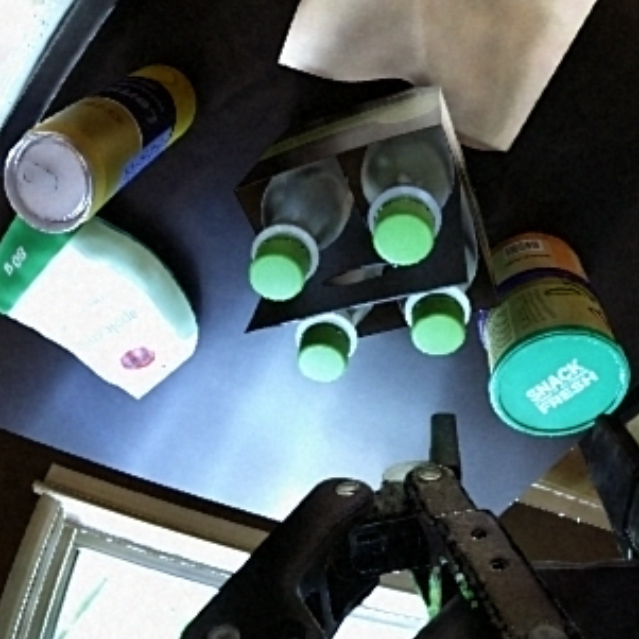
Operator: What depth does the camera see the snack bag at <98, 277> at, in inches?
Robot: approx. 16.8 inches
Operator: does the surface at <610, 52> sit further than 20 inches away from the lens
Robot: no
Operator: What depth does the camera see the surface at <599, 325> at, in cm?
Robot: approx. 29.5 centimetres
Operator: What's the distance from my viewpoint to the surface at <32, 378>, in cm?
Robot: approx. 54.5 centimetres
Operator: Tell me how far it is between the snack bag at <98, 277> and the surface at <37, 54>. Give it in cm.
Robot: approx. 18.2 centimetres
